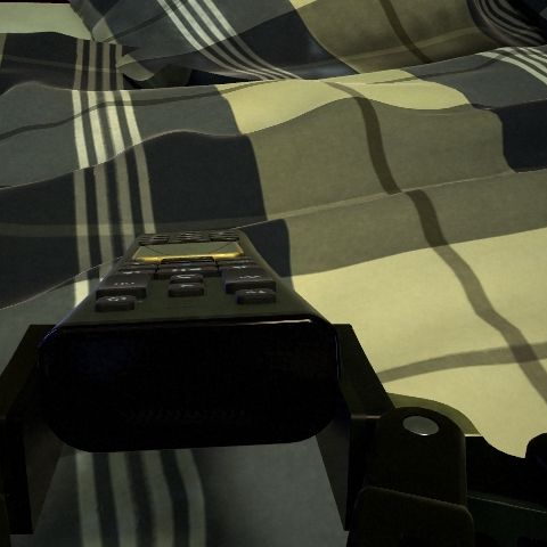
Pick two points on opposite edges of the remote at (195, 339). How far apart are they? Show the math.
Physical size ≈ 5.0 cm
Edge pixels: (37, 347), (338, 332)
Size in the image = √((338 − 37)² + (347 − 332)²) = 301 px
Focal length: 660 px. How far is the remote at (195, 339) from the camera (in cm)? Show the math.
Depth = focal length × physical size / size in the image = 660 × 5.0 / 301 = 11.0 cm
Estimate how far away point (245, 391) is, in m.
0.109
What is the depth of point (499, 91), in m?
0.432
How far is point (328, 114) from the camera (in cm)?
38.8
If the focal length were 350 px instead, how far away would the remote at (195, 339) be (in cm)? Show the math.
Depth = focal length × physical size / size in the image = 350 × 5.0 / 301 = 5.8 cm
